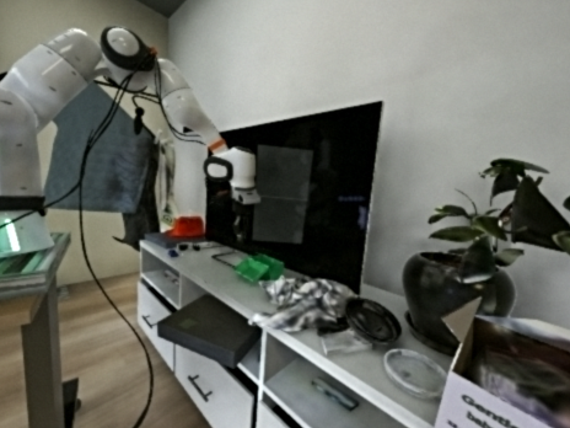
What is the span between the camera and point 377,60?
94.3cm

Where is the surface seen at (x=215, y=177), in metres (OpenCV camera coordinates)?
(-0.235, -0.123, 0.807)

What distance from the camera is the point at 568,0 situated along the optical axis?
0.591 metres

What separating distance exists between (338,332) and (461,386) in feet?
0.971

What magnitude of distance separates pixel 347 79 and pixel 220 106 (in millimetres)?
1060

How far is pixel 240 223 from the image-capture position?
85.1 cm

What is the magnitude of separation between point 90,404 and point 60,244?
755 mm

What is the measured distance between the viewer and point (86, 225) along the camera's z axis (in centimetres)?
207.3

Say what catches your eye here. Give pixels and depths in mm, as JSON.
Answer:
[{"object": "white round lid", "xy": [409, 367], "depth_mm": 459}, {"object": "red hat", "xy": [188, 223], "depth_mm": 1353}, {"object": "black disc", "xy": [356, 310], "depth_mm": 596}, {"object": "plant saucer", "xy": [448, 352], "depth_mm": 497}, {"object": "potted plant", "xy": [447, 271], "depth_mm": 488}]

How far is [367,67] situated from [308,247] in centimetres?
80.3

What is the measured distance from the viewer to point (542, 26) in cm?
62.3

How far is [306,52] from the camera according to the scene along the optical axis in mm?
1194

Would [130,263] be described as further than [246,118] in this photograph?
Yes

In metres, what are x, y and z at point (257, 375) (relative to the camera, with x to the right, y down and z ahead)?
(-0.077, 0.472, 0.658)

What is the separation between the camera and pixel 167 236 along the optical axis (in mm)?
1329

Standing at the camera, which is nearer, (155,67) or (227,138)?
(155,67)

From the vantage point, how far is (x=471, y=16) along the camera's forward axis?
732 mm

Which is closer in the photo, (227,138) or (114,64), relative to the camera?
(114,64)
